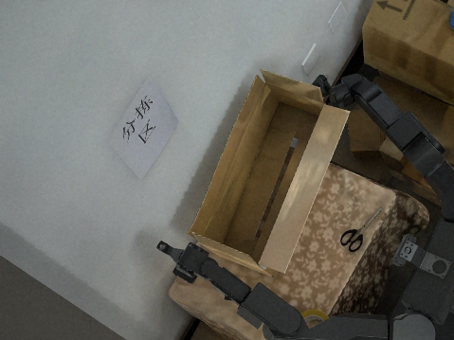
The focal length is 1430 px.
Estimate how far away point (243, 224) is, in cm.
449.6
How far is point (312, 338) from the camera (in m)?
3.93
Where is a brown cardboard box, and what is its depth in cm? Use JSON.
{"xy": [227, 222], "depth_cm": 447.5}
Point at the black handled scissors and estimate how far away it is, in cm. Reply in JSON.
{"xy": [369, 222], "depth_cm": 441.7}
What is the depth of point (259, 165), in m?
4.53
